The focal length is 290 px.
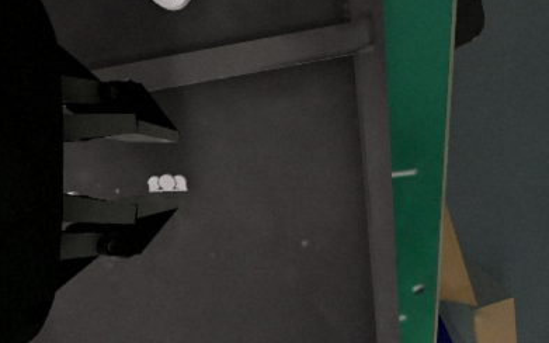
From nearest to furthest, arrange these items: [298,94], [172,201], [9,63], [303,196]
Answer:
[9,63] → [172,201] → [298,94] → [303,196]

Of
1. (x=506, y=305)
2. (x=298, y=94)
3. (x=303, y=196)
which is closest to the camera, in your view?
(x=298, y=94)

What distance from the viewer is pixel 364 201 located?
0.201m

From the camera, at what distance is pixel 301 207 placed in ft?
0.664

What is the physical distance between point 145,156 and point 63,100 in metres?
0.100

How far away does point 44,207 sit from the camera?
0.227 feet

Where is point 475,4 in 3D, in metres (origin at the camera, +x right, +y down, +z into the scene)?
(0.450, -0.371, 0.639)

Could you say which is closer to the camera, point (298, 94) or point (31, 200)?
point (31, 200)

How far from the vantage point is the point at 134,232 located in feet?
0.407

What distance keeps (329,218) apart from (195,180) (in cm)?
9.7

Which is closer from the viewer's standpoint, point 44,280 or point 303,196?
point 44,280

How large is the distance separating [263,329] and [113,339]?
12.5 cm

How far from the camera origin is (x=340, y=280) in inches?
8.68

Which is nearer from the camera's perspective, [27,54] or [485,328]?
[27,54]

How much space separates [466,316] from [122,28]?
4.192ft

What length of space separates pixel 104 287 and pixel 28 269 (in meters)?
0.189

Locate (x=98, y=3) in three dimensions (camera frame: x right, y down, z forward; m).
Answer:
(-0.099, -0.095, 0.166)

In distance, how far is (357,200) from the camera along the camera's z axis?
7.88 inches

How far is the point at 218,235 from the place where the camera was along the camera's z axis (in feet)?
0.688

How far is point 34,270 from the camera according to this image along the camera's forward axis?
67 mm

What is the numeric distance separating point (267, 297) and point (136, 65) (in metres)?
0.185

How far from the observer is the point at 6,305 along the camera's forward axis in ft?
0.200

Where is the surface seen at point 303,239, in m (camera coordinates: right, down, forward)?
(0.022, 0.050, 0.210)
